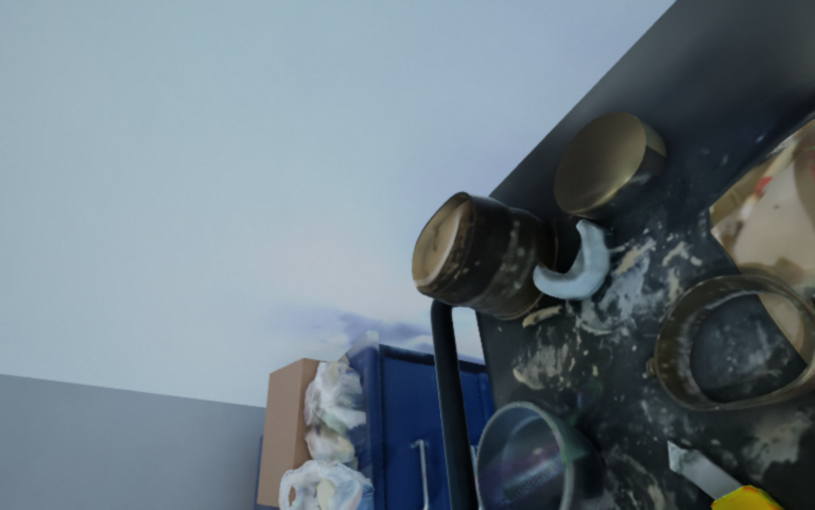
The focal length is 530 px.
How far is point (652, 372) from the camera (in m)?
0.396
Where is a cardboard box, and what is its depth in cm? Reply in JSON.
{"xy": [288, 402], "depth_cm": 99.6}
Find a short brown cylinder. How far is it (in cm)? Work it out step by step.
Pixel: (630, 160)
Edge pixels: (574, 214), (643, 122)
Span in the image = sqrt((643 - 574)^2 + (214 - 122)^2) = 115 px
Real span ≈ 9.8 cm
Depth = focal length * real span / span in the image = 530 * 9.8 / 115 = 45.2 cm
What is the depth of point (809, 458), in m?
0.317
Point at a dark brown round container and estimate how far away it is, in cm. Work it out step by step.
Pixel: (483, 252)
Edge pixels: (463, 307), (502, 203)
Span in the image = sqrt((502 - 463)^2 + (307 - 203)^2) = 111 px
Real span ≈ 11.5 cm
Depth = focal length * real span / span in the image = 530 * 11.5 / 111 = 54.9 cm
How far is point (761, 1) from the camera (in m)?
0.420
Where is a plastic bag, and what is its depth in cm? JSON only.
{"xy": [327, 412], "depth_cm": 85.0}
